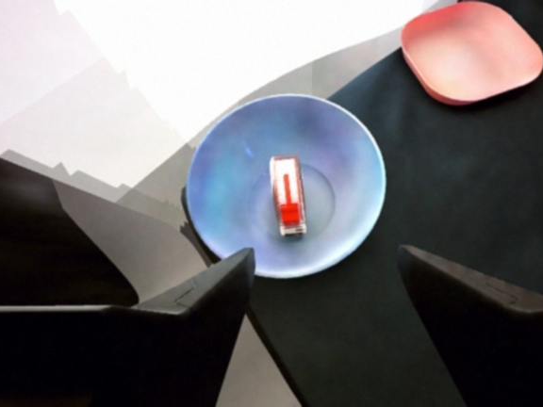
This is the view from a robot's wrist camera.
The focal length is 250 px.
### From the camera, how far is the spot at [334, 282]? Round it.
About 0.22 m.

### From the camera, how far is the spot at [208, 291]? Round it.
About 0.07 m.

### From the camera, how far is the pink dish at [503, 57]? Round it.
About 0.26 m.

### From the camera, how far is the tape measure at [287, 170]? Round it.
About 0.19 m.

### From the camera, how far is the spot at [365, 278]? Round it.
About 0.22 m.

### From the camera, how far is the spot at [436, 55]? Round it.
About 0.28 m.

